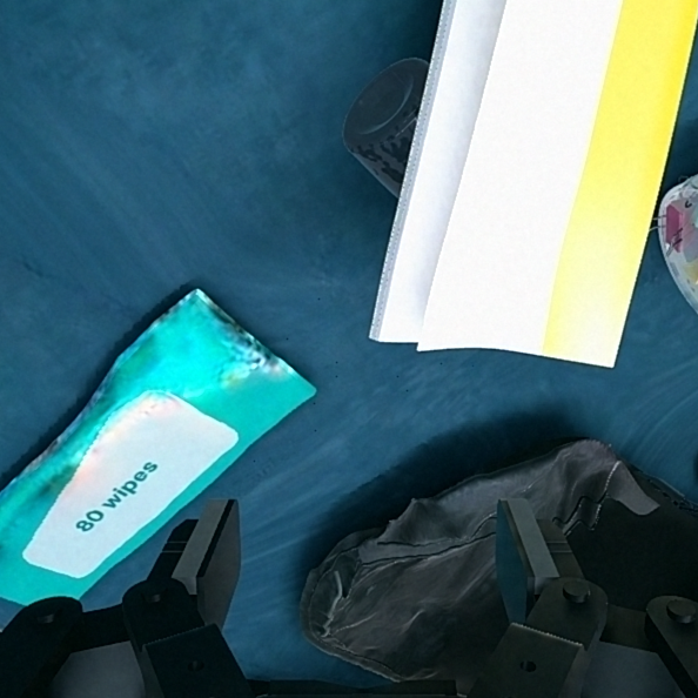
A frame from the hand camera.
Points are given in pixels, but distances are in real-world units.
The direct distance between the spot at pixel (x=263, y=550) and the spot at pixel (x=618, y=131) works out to 13.8 inches.
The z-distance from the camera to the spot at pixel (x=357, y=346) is 17.6 inches.
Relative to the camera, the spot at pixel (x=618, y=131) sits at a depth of 14.5 inches.
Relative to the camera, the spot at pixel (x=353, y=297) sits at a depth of 16.8 inches.
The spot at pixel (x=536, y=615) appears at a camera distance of 5.5 inches.
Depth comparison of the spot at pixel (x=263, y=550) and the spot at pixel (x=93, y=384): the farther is the spot at pixel (x=263, y=550).
